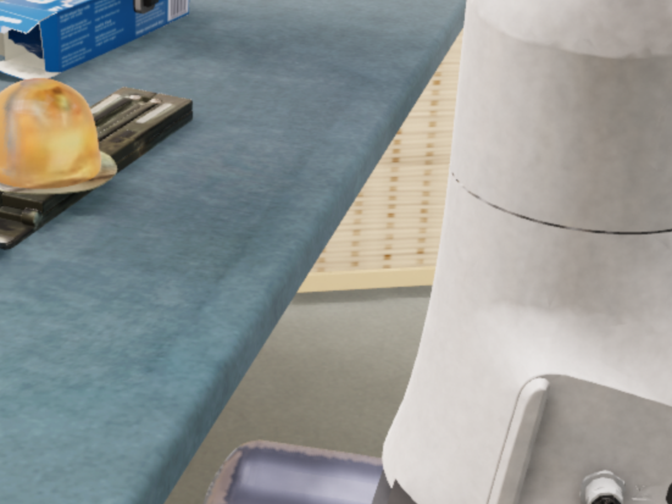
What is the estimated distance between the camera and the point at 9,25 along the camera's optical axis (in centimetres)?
106.2

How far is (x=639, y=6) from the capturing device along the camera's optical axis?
0.488 meters

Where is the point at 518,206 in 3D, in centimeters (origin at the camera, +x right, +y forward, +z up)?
(6.8, 52.4, 1.7)

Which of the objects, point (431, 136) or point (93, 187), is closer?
point (93, 187)

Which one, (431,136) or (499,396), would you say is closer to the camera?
(499,396)

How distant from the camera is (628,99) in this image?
1.622 feet

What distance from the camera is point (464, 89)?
540mm

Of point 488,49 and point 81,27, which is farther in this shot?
point 81,27

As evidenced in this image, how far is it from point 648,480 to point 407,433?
0.106m

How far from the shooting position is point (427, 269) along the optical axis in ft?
7.769

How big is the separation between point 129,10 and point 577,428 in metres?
0.731

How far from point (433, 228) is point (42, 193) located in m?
1.535

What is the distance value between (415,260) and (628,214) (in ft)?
6.073

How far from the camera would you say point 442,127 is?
2270 mm

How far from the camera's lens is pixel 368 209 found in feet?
7.555

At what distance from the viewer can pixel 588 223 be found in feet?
1.692

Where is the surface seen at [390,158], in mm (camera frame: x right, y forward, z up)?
(88, 2272, 150)
